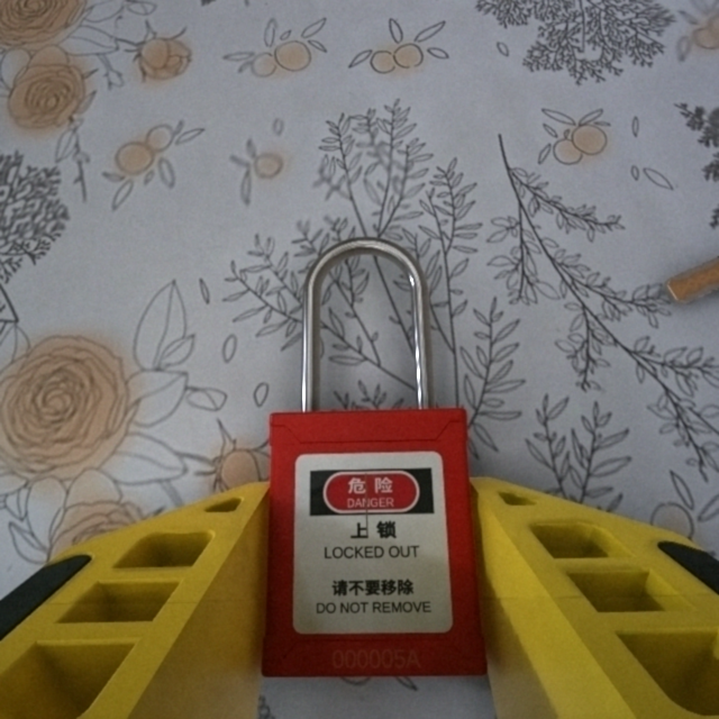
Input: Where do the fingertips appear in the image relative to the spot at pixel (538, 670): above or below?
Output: Above.
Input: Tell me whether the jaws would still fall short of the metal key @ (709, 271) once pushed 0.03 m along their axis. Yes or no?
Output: Yes.
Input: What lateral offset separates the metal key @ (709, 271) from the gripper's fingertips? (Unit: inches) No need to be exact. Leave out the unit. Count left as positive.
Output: -3
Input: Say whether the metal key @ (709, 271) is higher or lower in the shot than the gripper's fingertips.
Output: Higher.
